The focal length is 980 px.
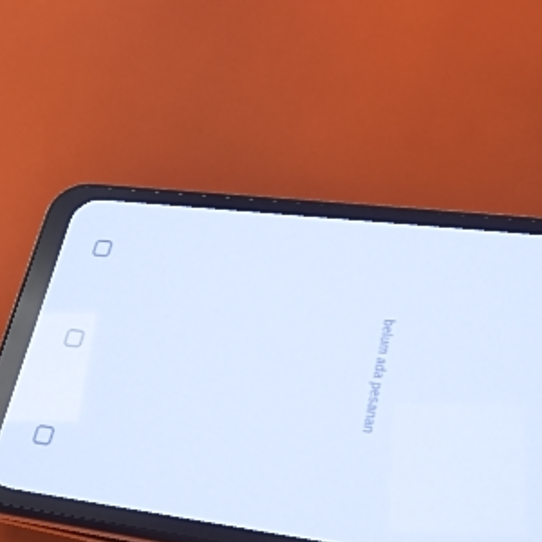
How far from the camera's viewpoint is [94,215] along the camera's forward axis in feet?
0.73

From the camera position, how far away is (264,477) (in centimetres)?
18.6

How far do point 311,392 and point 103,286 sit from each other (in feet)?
0.18

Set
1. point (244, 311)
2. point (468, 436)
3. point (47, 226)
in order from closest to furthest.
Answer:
point (468, 436) → point (244, 311) → point (47, 226)

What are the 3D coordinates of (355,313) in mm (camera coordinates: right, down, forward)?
(17, 9, 197)

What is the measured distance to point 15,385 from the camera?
0.21 metres

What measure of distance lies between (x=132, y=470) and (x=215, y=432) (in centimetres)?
1.8

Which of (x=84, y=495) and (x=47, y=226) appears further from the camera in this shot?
(x=47, y=226)

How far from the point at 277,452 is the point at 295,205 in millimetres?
55

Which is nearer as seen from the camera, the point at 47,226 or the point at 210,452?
the point at 210,452

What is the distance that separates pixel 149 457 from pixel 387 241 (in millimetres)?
65

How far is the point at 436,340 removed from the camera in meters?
0.19

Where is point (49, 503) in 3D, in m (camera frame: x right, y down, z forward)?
(-0.044, 0.046, 0.195)

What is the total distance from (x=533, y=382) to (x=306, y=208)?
0.06 meters

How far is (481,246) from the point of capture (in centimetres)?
19.6

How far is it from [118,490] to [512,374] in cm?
7.9

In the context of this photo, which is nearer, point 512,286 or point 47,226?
point 512,286

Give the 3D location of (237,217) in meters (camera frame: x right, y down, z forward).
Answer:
(-0.007, -0.011, 0.214)

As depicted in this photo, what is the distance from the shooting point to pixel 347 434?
0.18m

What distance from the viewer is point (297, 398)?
0.628 ft

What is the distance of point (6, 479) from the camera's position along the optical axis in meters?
0.20

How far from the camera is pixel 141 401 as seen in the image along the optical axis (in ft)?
0.65

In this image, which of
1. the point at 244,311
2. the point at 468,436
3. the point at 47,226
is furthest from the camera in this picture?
the point at 47,226
